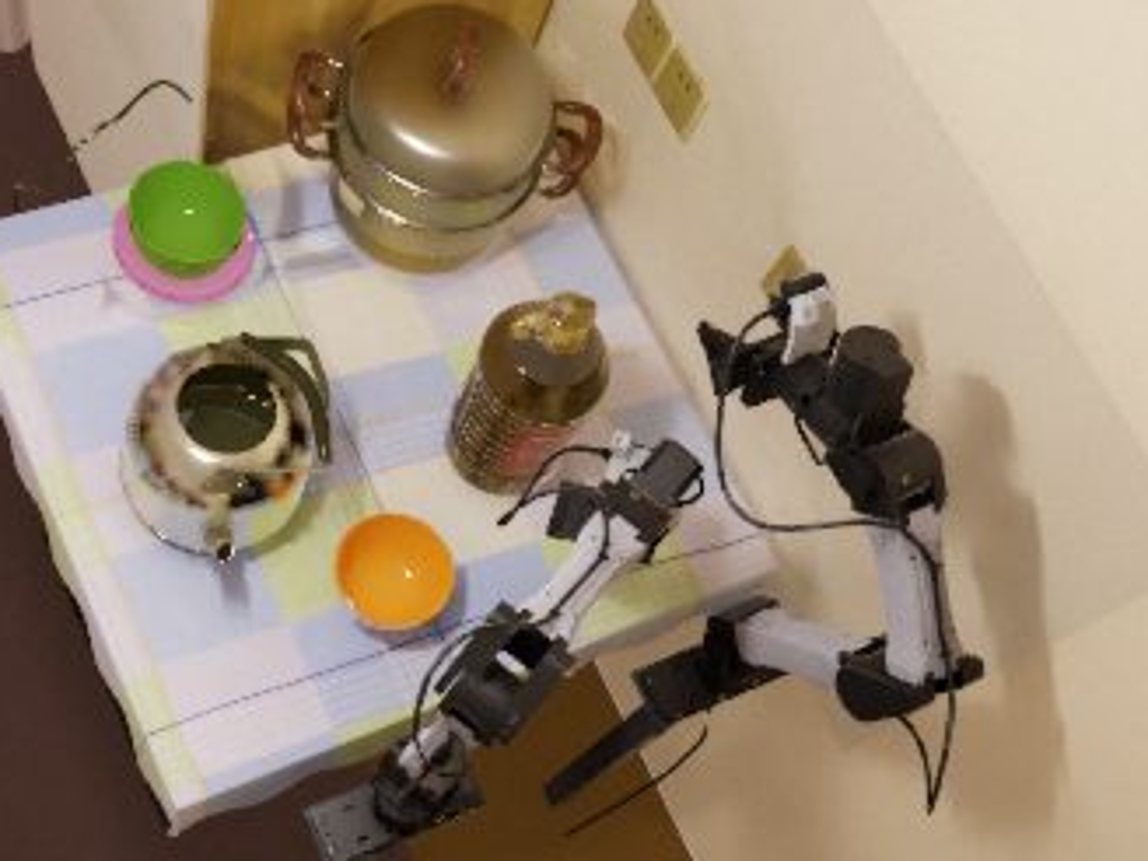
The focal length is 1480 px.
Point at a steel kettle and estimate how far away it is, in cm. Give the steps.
Pixel: (271, 421)
Opposite edges: (122, 448), (331, 448)
Span in pixels = 331 - 122 = 209 px
Real span ≈ 24.4 cm
Distance from the camera = focal length · real span / span in pixels = 1480 · 24.4 / 209 = 172.8 cm
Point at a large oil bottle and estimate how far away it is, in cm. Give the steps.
Pixel: (502, 439)
Opposite edges: (472, 362), (587, 419)
Span in pixels = √((587 - 472)² + (419 - 362)²) = 128 px
Real span ≈ 15.2 cm
Distance from the camera = focal length · real span / span in pixels = 1480 · 15.2 / 128 = 175.8 cm
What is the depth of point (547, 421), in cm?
172.1
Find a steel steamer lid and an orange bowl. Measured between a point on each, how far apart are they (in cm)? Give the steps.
Steel steamer lid: at (421, 99), depth ≈ 177.4 cm
Orange bowl: at (397, 568), depth ≈ 188.2 cm
Gap in the image plane ≈ 55.6 cm
Depth gap = 188.2 - 177.4 = 10.8 cm
Distance = √(gap in the image plane² + depth gap²) = √(55.6² + 10.8²) = 56.6 cm
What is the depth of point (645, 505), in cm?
151.1
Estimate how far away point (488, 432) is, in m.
1.797
